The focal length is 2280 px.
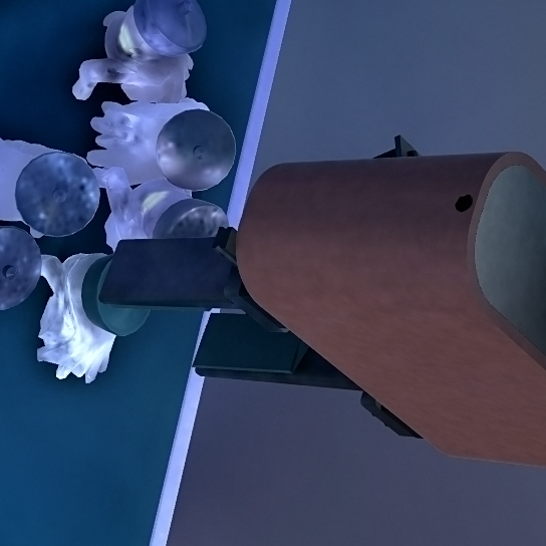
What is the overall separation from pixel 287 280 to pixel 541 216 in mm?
74

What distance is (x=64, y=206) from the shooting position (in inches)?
30.25

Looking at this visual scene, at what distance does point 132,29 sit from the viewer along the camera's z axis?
80.4cm

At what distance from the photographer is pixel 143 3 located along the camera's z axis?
2.608 feet

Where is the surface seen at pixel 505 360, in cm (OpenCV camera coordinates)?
(6.5, 2.5, 64.0)

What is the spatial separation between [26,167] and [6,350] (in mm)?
70

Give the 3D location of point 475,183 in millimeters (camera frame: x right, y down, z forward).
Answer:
(54, -24, 612)

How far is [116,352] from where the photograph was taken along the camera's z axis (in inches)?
32.15

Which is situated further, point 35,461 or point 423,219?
point 35,461

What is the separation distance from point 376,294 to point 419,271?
19 mm

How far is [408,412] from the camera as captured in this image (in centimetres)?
71.2

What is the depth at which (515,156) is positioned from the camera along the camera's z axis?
0.623 meters

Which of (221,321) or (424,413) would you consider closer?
(424,413)

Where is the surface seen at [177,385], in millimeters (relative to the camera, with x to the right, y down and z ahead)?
(-35, 41, 827)

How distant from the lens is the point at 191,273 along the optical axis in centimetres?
71.9

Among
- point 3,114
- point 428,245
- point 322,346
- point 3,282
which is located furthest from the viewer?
point 3,114

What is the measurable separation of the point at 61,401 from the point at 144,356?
0.037 meters

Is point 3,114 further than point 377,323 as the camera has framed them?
Yes

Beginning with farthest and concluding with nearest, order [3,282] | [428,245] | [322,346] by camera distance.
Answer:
[3,282] → [322,346] → [428,245]

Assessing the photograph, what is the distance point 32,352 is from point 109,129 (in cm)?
8.5

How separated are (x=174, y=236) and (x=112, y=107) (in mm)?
65

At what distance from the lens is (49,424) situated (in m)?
0.800

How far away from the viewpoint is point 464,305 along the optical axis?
0.614 metres
